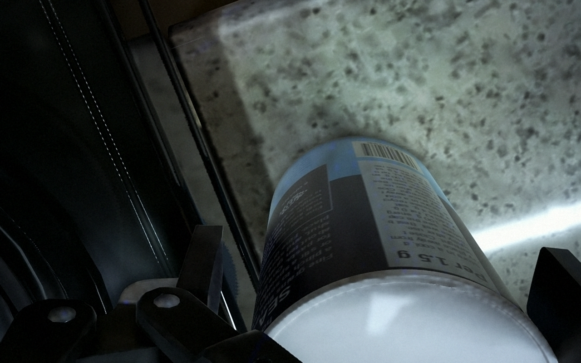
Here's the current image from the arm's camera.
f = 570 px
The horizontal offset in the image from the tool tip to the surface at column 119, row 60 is 82 millimetres to the left.
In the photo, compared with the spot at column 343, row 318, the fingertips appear higher.
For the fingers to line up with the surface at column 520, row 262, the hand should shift 92 millimetres to the right.
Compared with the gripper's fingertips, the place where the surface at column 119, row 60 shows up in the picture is higher.
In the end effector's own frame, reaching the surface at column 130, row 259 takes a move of 88 millimetres to the left, 31 millimetres down and 54 millimetres forward.
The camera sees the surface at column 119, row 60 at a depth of 194 millimetres.
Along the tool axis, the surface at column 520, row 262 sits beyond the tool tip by 100 millimetres.
